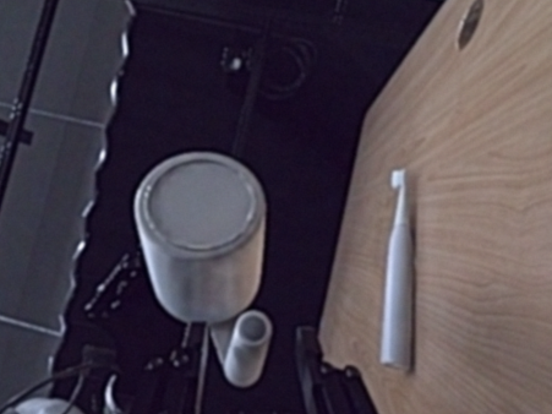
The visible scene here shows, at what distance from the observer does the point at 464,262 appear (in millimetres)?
286

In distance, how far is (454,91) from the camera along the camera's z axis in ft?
1.253

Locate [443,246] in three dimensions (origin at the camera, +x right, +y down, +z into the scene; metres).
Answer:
(0.142, 0.034, 0.327)

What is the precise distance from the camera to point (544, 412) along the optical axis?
0.596 ft

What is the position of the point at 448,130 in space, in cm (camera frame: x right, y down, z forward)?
(16.8, -7.6, 37.5)

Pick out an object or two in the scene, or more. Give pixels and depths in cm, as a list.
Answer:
- white electric toothbrush (397, 274): 37.3 cm
- white cup (205, 271): 17.5 cm

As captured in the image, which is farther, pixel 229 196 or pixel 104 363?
pixel 104 363

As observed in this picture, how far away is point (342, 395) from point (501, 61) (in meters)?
0.287

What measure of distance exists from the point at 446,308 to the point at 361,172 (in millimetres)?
534

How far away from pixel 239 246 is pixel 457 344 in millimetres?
192

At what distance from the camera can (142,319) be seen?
261 mm

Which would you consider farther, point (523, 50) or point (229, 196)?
point (523, 50)

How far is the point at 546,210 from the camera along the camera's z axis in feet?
0.693

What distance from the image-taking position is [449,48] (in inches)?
16.72

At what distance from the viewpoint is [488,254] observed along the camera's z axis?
0.256 metres

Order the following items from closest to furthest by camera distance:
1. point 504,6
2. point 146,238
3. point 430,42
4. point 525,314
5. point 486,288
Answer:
point 146,238 → point 525,314 → point 486,288 → point 504,6 → point 430,42

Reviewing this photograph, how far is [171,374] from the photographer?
137 millimetres

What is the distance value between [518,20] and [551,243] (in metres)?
0.185
